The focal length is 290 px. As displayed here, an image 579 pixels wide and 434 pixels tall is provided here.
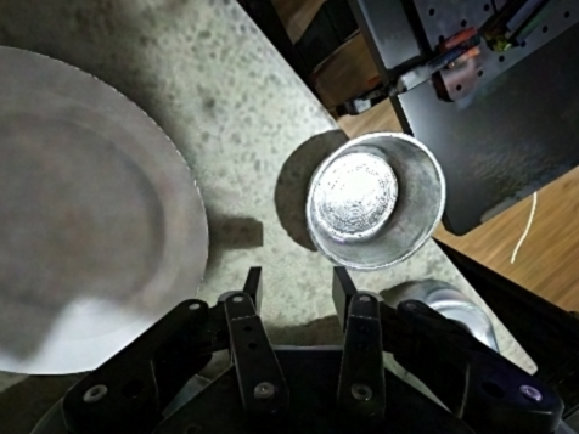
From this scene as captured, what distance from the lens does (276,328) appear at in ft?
0.94

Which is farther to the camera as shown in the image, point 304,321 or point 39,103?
point 304,321

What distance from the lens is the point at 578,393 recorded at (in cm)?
33.9

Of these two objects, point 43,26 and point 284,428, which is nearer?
point 284,428

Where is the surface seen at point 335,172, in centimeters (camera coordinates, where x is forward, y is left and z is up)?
(25.0, -4.0, 3.9)

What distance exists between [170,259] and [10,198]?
124 millimetres

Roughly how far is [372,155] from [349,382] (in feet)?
0.68

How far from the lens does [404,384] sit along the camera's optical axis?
0.09 metres

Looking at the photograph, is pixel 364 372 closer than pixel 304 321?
Yes

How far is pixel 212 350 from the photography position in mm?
124

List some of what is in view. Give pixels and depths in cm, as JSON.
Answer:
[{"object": "small silver metal bowl", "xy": [360, 213], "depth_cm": 26.5}]

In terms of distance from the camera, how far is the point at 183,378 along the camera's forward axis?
0.368ft

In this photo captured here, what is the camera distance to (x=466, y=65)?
0.29 metres

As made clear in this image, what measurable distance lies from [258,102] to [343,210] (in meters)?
0.12

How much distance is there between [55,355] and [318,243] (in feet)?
0.75

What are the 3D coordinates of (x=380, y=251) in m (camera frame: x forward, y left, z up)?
(0.254, -0.080, -0.030)

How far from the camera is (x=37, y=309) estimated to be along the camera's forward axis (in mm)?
234

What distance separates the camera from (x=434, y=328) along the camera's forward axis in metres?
0.11
